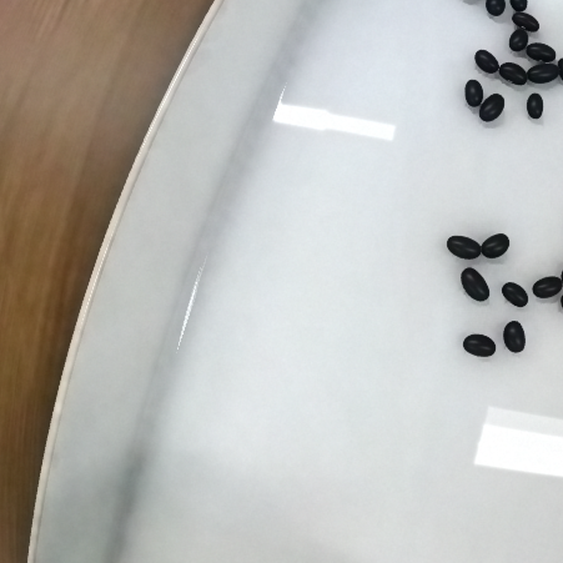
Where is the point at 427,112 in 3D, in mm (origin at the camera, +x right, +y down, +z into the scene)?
(41, -49, 136)

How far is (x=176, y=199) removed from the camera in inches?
4.98

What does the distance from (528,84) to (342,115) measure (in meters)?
0.058

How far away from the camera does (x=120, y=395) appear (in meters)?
0.129

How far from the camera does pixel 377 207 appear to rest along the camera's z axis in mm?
136

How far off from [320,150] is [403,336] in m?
0.057

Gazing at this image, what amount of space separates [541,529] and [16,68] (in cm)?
23.5

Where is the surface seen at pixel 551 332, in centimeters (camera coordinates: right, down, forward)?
(7.4, 1.4, 12.6)

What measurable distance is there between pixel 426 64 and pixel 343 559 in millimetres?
148

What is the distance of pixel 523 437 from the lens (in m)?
0.125

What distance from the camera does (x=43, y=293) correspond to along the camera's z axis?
15.3 cm

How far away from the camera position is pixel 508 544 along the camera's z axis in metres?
0.124

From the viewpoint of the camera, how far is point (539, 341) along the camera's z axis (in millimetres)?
127

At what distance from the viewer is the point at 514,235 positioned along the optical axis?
0.425 ft

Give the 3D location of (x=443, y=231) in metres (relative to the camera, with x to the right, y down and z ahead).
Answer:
(0.044, -0.014, 0.133)

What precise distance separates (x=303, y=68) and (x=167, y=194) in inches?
2.24

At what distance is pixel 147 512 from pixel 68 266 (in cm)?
7.9

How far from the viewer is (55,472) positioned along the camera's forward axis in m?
0.115
